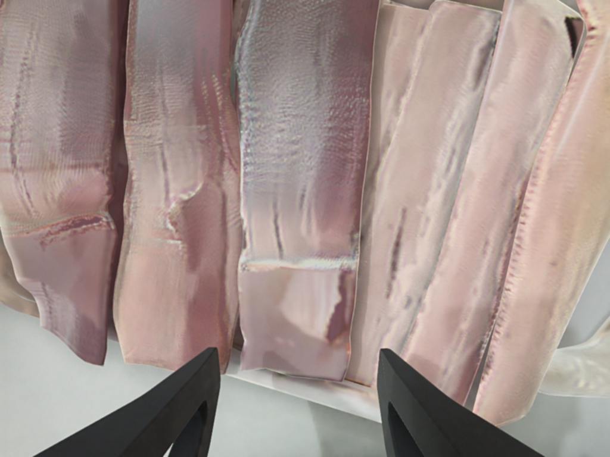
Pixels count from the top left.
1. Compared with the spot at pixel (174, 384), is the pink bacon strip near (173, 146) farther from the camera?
Yes
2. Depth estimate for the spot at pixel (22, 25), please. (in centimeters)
12.1 cm from the camera.
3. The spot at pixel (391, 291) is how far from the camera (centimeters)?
That's 14.6 cm.
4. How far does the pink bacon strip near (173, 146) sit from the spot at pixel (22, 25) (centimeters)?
Somewhere around 6.1 cm.
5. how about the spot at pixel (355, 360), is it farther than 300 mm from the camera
No
